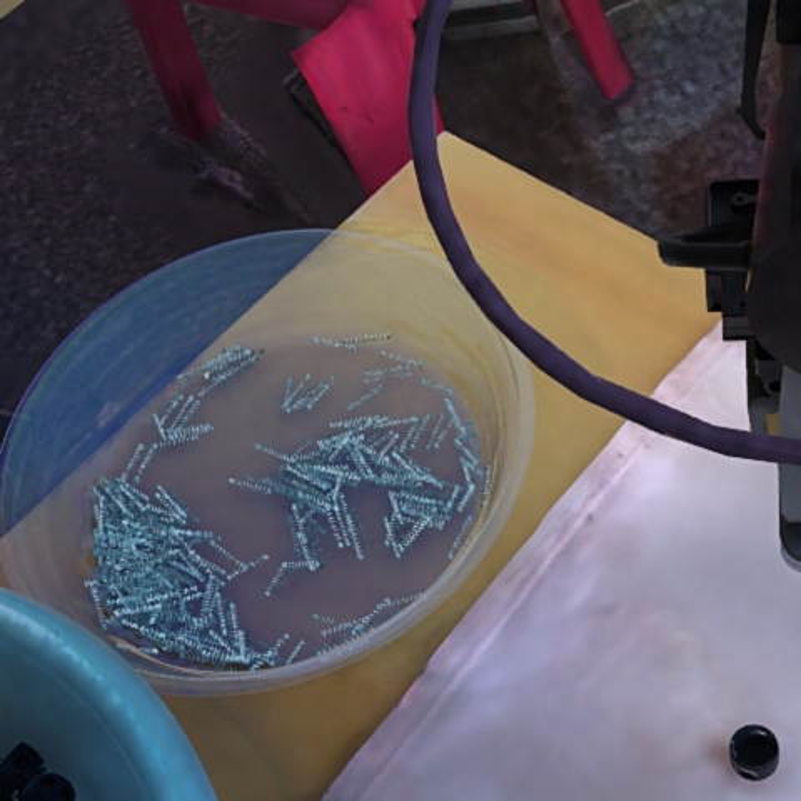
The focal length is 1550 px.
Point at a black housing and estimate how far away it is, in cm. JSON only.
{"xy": [760, 755], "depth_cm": 52.1}
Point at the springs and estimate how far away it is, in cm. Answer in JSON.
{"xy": [341, 474], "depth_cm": 61.3}
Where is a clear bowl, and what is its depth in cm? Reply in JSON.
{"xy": [259, 286], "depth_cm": 65.3}
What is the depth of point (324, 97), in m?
1.175
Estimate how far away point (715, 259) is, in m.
0.359
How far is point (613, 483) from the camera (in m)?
0.594
